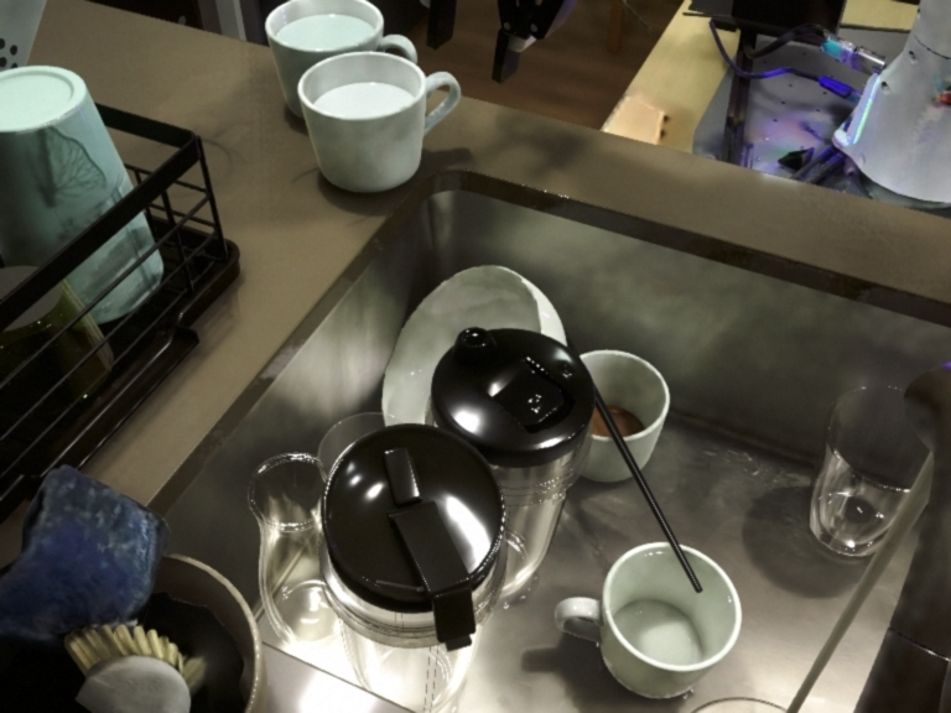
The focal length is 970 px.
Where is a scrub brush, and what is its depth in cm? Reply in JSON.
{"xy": [105, 687], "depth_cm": 38.0}
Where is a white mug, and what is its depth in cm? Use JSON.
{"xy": [367, 128], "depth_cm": 66.5}
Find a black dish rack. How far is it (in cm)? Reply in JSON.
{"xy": [141, 359], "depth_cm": 59.2}
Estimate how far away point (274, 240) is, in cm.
68.0
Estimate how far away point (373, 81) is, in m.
0.732
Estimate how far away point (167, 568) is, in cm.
46.0
